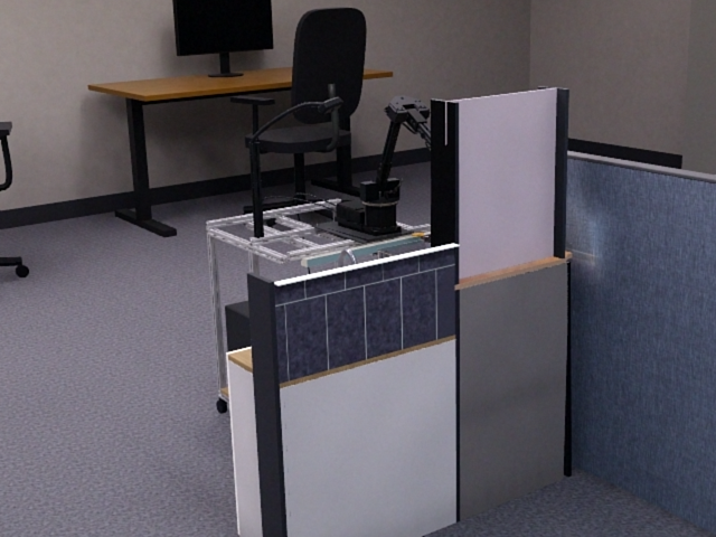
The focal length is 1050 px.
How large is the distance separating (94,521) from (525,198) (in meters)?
1.315

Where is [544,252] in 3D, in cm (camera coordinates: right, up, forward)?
(45.4, 4.0, 256.1)

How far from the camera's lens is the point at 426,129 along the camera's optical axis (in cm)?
257.0

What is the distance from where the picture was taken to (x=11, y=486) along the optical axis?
9.148 feet

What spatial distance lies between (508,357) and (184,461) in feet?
3.199

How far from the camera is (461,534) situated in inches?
97.94

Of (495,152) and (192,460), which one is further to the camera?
(192,460)

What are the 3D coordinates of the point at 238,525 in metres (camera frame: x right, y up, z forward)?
(-0.277, -0.597, 2.446)

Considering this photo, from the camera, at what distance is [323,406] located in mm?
2231

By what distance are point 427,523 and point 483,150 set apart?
88.3cm

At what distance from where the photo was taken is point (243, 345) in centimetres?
304.3

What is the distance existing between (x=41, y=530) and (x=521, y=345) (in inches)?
49.23

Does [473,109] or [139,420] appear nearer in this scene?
[473,109]

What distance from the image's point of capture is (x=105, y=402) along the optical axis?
10.888 ft

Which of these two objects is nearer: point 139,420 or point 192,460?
point 192,460

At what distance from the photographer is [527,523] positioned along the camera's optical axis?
2529 mm

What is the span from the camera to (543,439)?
104.66 inches

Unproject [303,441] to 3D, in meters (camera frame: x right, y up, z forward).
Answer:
(-0.115, -0.365, 2.219)

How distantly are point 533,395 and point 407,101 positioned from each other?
2.612 ft

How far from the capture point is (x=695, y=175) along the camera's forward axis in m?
2.316

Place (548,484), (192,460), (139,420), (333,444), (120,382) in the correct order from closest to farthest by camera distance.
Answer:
(333,444), (548,484), (192,460), (139,420), (120,382)

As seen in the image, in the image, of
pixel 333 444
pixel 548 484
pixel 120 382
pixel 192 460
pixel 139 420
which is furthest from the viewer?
pixel 120 382

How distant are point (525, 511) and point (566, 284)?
22.32 inches
